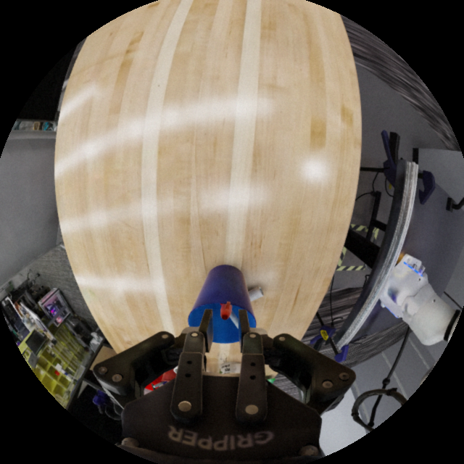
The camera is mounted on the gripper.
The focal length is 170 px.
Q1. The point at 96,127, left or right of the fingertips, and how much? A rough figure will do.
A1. 0.23 m left

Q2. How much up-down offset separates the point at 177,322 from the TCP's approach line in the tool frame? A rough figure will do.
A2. 0.12 m down

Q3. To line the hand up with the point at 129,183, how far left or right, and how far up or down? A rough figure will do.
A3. 0.15 m left / 0.15 m up

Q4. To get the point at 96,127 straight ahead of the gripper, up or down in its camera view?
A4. up

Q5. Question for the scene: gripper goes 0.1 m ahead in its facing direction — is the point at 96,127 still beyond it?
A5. no

